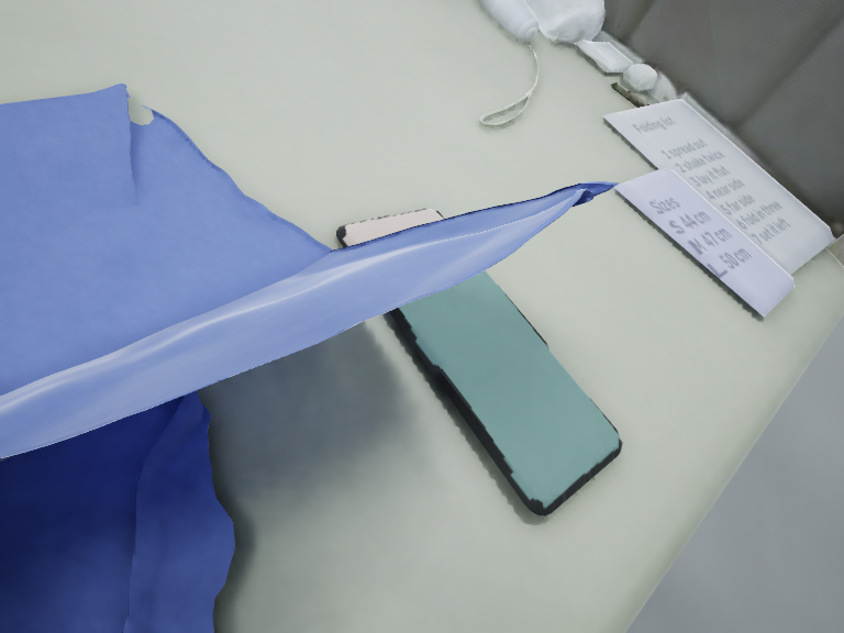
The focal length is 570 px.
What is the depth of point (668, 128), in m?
0.546
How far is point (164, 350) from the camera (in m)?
0.177
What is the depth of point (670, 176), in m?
0.491
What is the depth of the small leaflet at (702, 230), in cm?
43.6
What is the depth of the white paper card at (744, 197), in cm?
51.2
